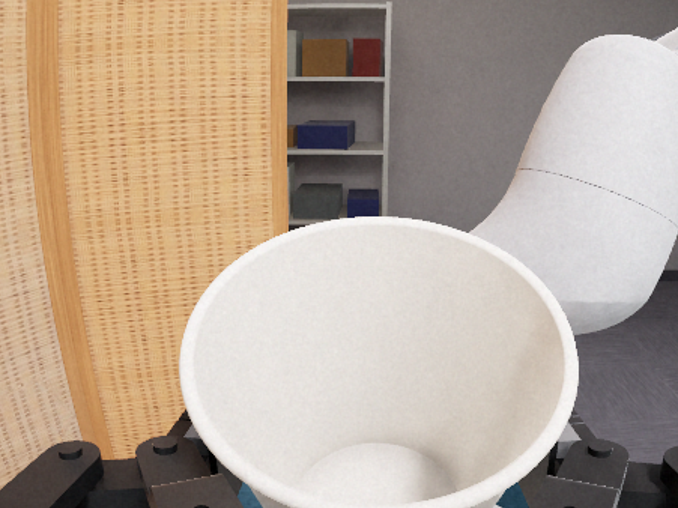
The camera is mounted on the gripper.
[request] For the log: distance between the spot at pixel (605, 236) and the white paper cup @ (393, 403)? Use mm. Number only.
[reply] 182
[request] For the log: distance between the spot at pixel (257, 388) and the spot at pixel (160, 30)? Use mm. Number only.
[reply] 1079
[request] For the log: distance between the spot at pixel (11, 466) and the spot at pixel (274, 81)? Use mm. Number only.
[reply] 993
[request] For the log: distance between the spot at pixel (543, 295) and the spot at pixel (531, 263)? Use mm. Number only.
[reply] 204
